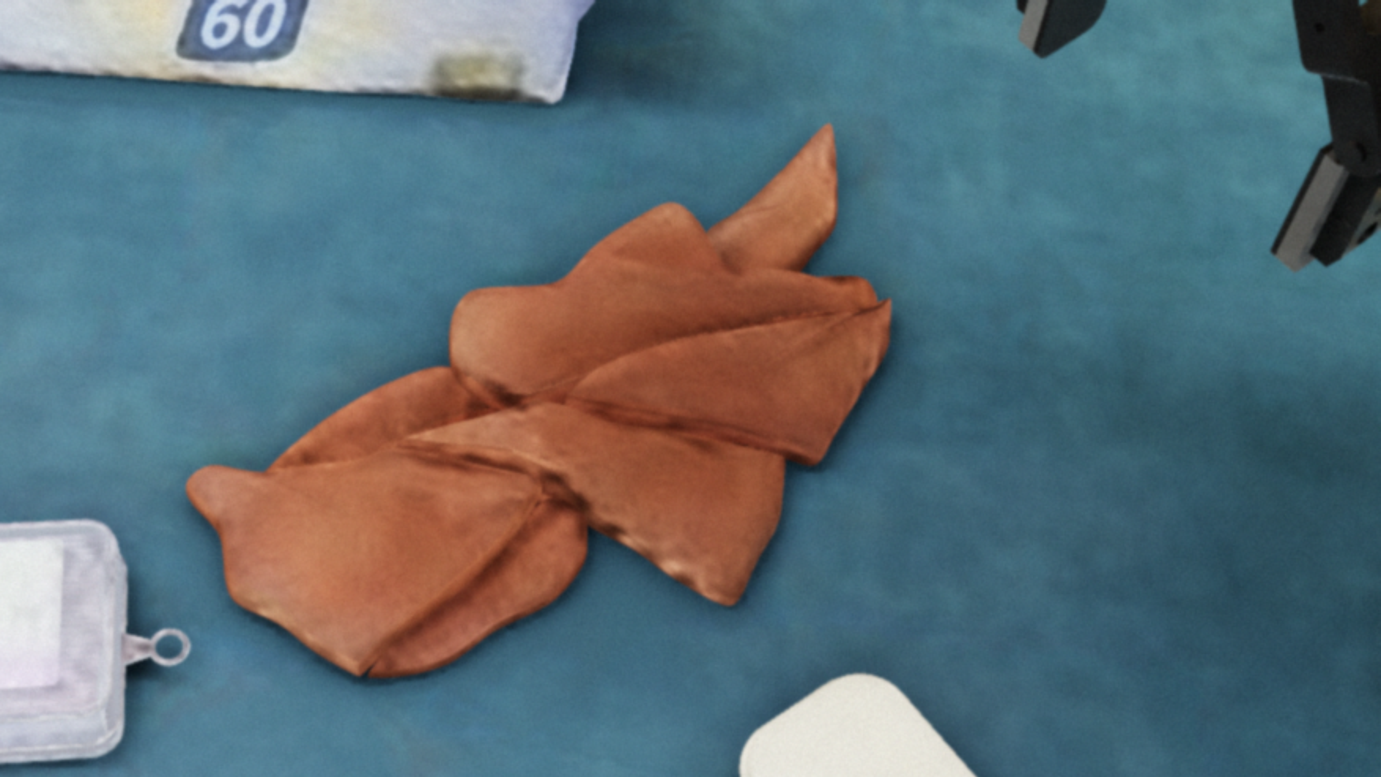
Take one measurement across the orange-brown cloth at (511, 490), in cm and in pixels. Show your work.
Real size ~ 20.8 cm
Edges: (253, 611), (891, 312)
Size in pixels = sqrt((891 - 253)**2 + (611 - 312)**2) = 705 px
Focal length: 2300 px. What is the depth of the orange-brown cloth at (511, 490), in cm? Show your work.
Depth = focal length * real size / size in pixels = 2300 * 20.8 / 705 = 67.9 cm
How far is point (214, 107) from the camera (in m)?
0.727
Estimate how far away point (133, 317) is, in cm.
68.3
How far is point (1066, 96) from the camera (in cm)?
74.2
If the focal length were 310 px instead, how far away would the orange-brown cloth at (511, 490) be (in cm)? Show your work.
Depth = focal length * real size / size in pixels = 310 * 20.8 / 705 = 9.1 cm
